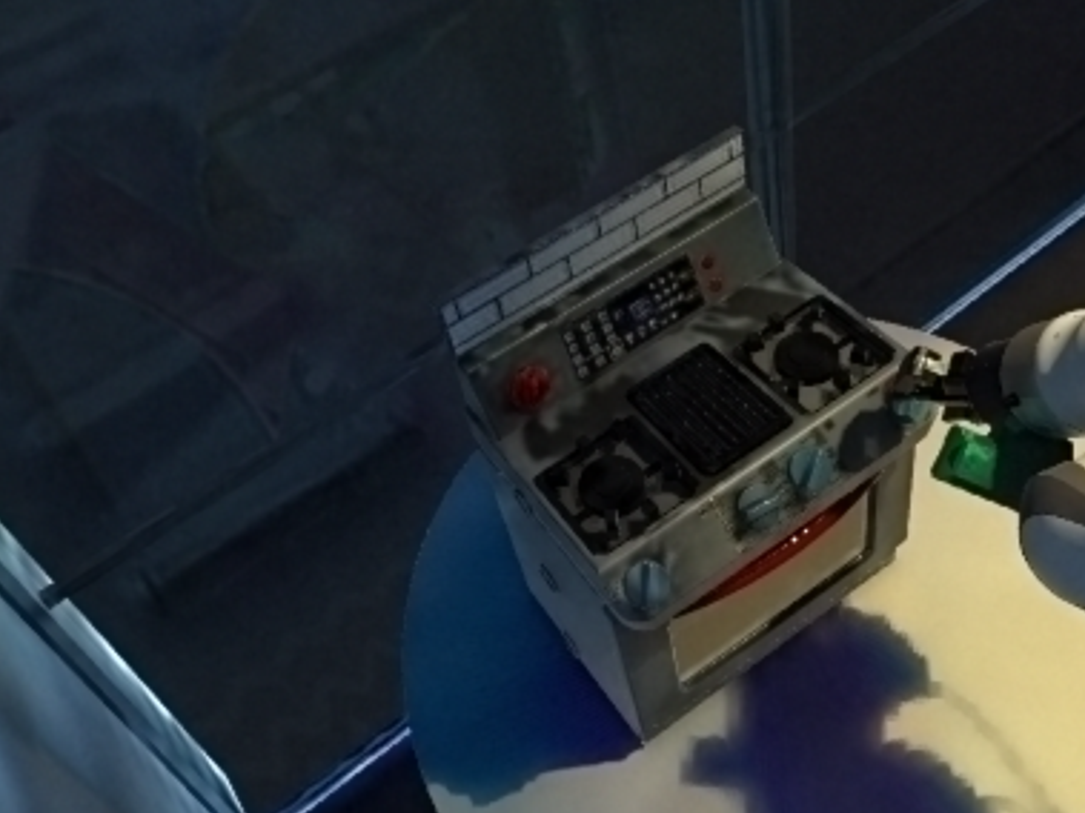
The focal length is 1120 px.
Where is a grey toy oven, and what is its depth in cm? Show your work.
Location: (705, 359)
Endpoints: (512, 541), (843, 300)
Size in pixels = √((843 − 512)² + (541 − 300)²) = 409 px
Actual size ≈ 42.7 cm
Depth = focal length × actual size / size in pixels = 1120 × 42.7 / 409 = 116.9 cm
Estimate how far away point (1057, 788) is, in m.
1.100
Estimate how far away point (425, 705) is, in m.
1.293
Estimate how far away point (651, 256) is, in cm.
110.3
